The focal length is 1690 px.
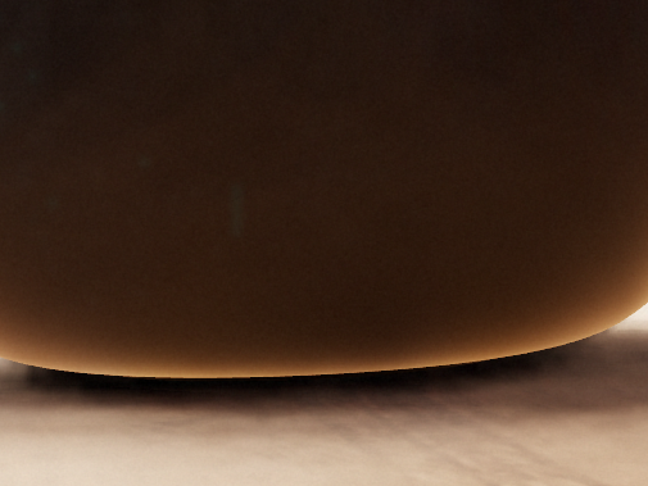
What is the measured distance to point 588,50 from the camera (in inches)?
9.15

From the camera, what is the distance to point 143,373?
26.0 centimetres

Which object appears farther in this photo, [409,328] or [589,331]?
[589,331]

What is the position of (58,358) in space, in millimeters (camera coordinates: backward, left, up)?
(-260, 41, -18)

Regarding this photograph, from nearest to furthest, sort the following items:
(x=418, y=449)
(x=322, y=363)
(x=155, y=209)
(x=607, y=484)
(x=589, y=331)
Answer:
(x=607, y=484) → (x=418, y=449) → (x=155, y=209) → (x=322, y=363) → (x=589, y=331)

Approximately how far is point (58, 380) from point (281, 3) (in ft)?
0.318

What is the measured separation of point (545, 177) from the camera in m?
0.235

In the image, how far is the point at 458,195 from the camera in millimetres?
231

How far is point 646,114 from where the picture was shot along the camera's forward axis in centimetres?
24.2

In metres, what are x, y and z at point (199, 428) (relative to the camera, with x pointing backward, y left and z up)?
(-0.220, 0.016, -0.024)

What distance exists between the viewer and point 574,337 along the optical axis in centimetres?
27.1

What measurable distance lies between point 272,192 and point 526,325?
1.95 inches

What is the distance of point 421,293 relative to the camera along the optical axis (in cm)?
23.8

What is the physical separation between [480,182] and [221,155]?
3.6 centimetres

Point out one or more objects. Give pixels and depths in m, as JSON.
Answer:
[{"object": "black bowl", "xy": [381, 63], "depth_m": 0.222}]

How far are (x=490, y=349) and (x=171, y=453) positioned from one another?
72mm

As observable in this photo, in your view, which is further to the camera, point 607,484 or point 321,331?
point 321,331

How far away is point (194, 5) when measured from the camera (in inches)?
8.65
